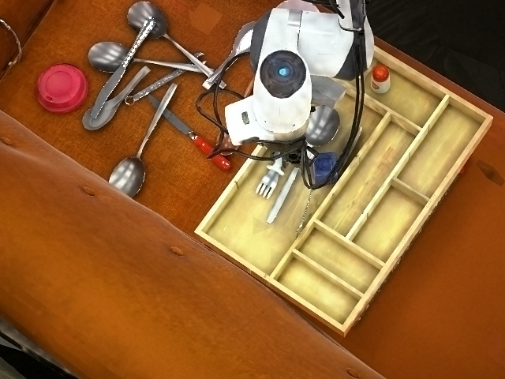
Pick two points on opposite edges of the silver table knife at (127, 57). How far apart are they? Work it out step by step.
Actual span ≈ 21.9 cm
Opposite edges: (91, 114), (153, 17)
Span in the image = √((153 - 91)² + (114 - 17)²) = 115 px
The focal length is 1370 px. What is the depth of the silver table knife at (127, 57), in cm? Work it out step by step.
Distance = focal length × actual span / span in the image = 1370 × 21.9 / 115 = 260.9 cm
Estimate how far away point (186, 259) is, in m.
2.181
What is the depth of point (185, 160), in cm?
247.5
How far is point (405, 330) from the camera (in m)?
2.355
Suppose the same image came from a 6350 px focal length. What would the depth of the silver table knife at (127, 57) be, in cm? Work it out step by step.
Distance = focal length × actual span / span in the image = 6350 × 21.9 / 115 = 1209.3 cm
